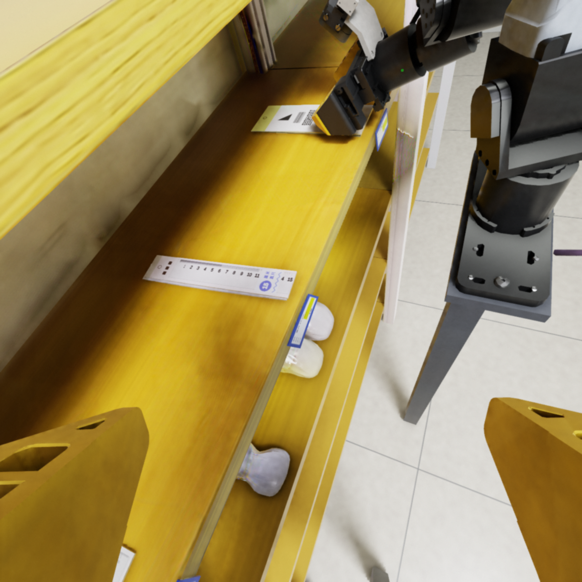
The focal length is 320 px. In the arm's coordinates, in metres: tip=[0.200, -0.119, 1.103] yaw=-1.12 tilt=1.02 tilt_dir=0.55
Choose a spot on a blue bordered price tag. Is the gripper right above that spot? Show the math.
Blue bordered price tag: at (293, 341)
Spot straight below the gripper: (365, 492)
Gap right in the picture ≈ -0.047 m
Gap up in the picture ≈ 0.119 m
Picture right, in the arm's axes = (cos(yaw), sin(yaw)) = (cos(-1.12), sin(-1.12)) = (0.436, -0.900)
Picture up, in the arm's axes = (-sin(yaw), cos(yaw)) = (0.900, 0.436)
Move = gap right × picture right + gap up × picture up = -0.047 × (0.436, -0.900) + 0.119 × (0.900, 0.436) = (0.087, 0.094) m
Target = tip + move = (0.200, -0.119) + (0.087, 0.094) = (0.287, -0.025) m
Length of the move = √(0.087² + 0.094²) = 0.128 m
Lined up (within 0.02 m)? 0.128 ≥ 0.02, so no
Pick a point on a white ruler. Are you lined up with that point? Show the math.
White ruler: at (266, 282)
Spot straight below the gripper: (365, 492)
Gap right in the picture ≈ -0.072 m
Gap up in the picture ≈ 0.184 m
Picture right, in the arm's axes = (cos(yaw), sin(yaw)) = (cos(-1.12), sin(-1.12)) = (0.436, -0.900)
Picture up, in the arm's axes = (-sin(yaw), cos(yaw)) = (0.900, 0.436)
Move = gap right × picture right + gap up × picture up = -0.072 × (0.436, -0.900) + 0.184 × (0.900, 0.436) = (0.134, 0.145) m
Target = tip + move = (0.200, -0.119) + (0.134, 0.145) = (0.334, 0.026) m
Length of the move = √(0.134² + 0.145²) = 0.197 m
Lined up (within 0.02 m)? 0.197 ≥ 0.02, so no
